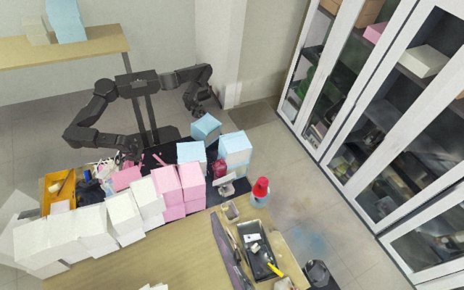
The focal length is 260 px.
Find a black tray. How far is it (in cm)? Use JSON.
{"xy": [256, 233], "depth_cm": 152.6}
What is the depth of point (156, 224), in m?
1.473
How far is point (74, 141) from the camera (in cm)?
143.7
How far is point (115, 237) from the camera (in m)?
1.293
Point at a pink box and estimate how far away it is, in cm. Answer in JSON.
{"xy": [189, 172], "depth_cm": 138.7}
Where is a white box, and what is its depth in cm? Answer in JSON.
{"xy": [93, 237], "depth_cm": 115.5}
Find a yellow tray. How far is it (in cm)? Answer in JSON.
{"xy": [69, 183], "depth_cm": 161.7}
